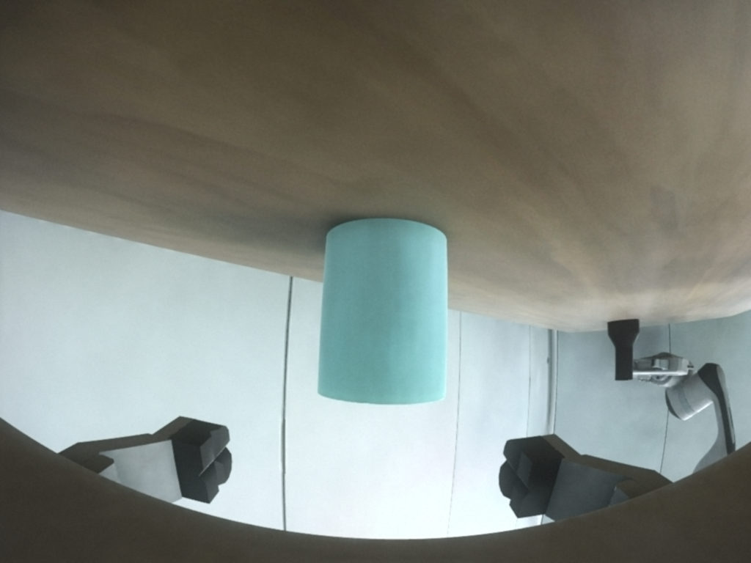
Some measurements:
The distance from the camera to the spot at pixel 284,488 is 30.8 cm.
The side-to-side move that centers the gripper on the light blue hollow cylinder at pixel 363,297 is 0.2 cm to the left.
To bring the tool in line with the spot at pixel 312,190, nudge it left.
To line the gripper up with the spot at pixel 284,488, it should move 9.6 cm to the left and 17.7 cm down.
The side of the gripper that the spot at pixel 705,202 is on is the right.
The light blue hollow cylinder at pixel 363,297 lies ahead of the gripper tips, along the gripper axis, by 5.7 cm.
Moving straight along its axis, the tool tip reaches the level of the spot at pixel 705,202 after 0.7 cm.
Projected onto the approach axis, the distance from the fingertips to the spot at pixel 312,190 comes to 3.8 cm.
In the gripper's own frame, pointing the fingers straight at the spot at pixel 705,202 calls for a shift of 14.7 cm to the right and 8.4 cm up.
